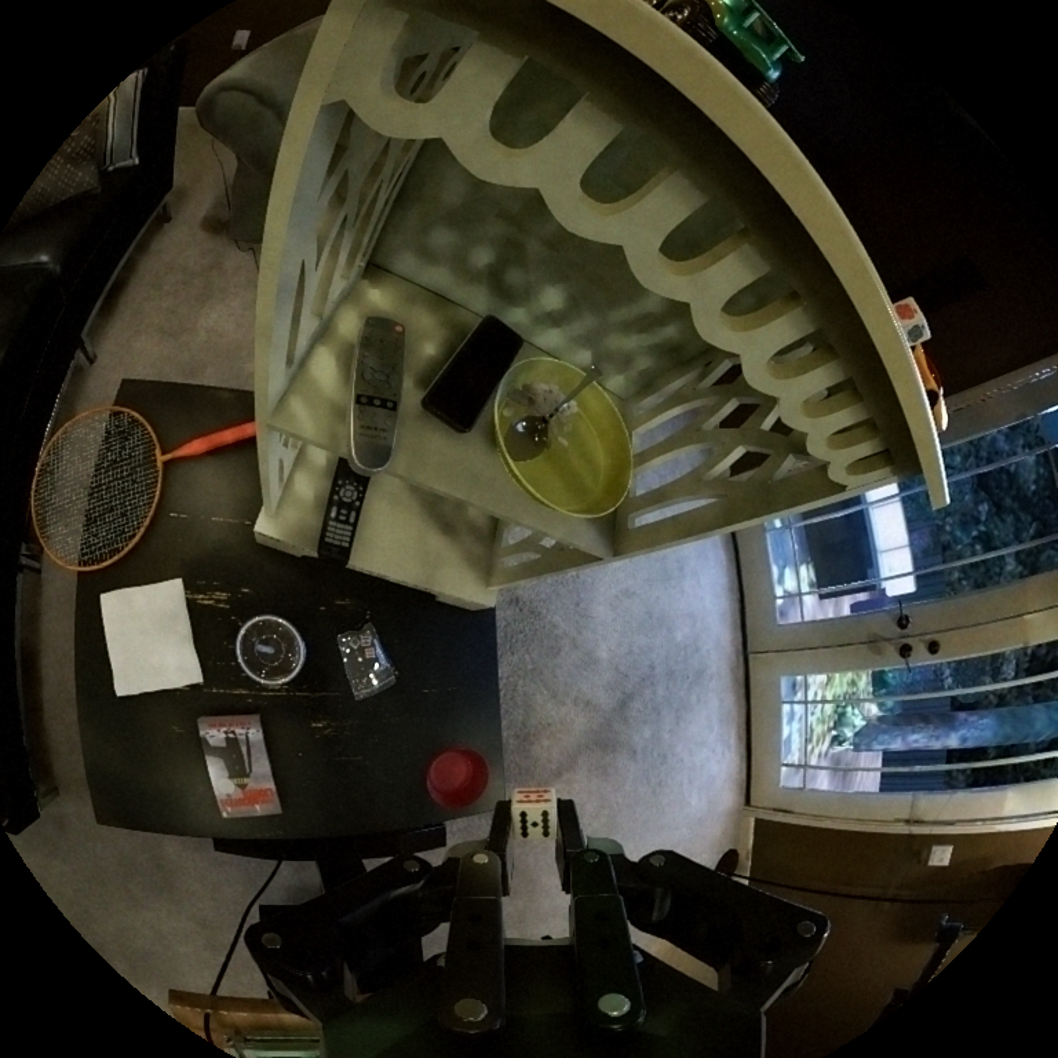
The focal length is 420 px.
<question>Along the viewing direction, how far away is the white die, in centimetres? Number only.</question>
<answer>12.2</answer>
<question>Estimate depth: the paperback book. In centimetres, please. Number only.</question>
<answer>46.0</answer>
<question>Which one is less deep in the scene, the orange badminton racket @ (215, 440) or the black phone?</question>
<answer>black phone</answer>
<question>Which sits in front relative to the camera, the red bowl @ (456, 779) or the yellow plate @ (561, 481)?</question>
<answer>yellow plate</answer>
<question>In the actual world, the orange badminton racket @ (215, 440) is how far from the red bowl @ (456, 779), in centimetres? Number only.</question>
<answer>74.2</answer>
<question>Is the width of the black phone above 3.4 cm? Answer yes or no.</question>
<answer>Yes</answer>
